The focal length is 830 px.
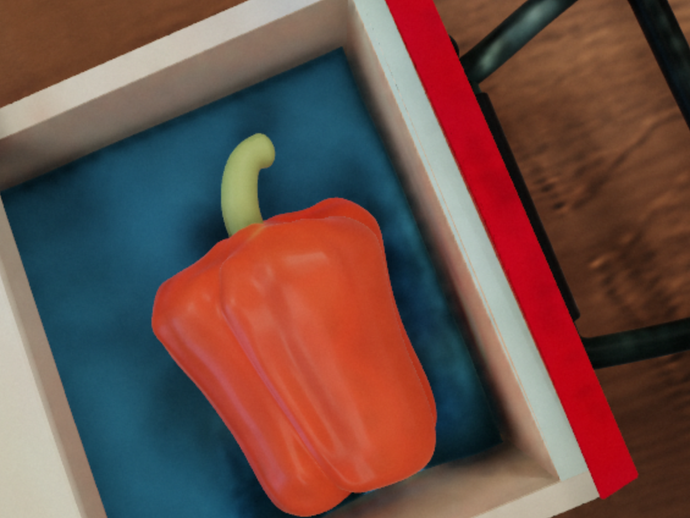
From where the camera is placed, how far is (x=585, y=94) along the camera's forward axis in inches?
9.77

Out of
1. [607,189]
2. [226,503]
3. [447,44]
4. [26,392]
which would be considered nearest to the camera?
[26,392]

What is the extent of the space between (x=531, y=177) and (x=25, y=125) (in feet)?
0.48

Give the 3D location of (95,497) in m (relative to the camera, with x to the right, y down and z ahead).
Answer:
(-0.046, 0.044, 0.150)

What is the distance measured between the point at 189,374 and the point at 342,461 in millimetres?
34

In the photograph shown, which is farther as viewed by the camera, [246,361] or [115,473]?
[115,473]

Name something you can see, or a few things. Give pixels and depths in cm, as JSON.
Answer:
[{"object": "bell pepper", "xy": [291, 330], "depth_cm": 15.1}, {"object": "drawer", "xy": [448, 180], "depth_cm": 16.1}]

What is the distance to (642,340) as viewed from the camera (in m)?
0.20

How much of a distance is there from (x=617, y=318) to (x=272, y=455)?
12.9cm

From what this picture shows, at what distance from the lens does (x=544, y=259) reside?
0.530 feet

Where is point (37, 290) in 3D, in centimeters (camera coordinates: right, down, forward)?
(-7.2, 0.7, 19.4)

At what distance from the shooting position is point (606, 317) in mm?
246

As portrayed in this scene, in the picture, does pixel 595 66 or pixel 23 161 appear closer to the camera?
pixel 23 161

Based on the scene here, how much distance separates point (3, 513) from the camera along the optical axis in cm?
14.2

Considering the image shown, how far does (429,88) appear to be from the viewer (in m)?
0.16

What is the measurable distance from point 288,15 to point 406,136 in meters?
0.03

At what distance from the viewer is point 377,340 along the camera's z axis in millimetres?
158

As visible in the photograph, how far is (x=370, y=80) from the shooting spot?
0.18 m
